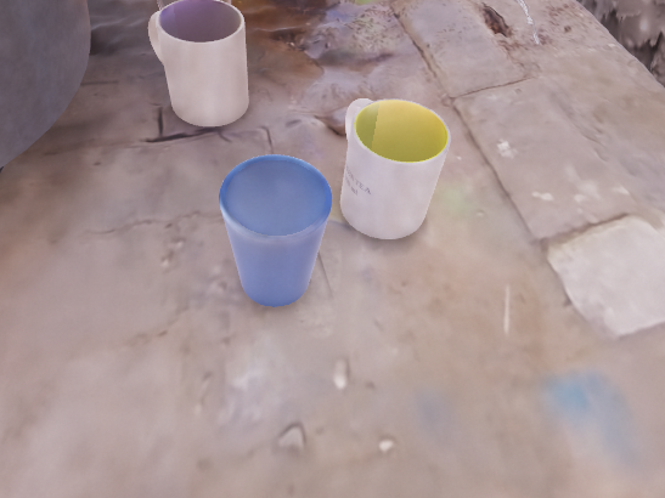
**Which has the larger depth value, the white mug located at (209, 74) or the blue tumbler located at (263, 211)?**
the white mug

**Compare the depth of the spot at pixel (225, 40) and the spot at pixel (259, 182); which is closer to the camera?**
the spot at pixel (259, 182)

**How far does the camera sit from the spot at pixel (311, 233)?**
334 mm

**Kindly provide the distance between the spot at pixel (225, 40) and the white mug located at (209, 74).**
36 mm

**Report the point-to-point distance between the spot at pixel (358, 177) and the blue tumbler located at (263, 211).**
116 mm

**Less than 200 mm between the lens and the spot at pixel (358, 177)? Return a boolean.**
false

**I'm trying to tell which is farther from the camera, the spot at pixel (383, 165) or the spot at pixel (219, 15).**
the spot at pixel (219, 15)

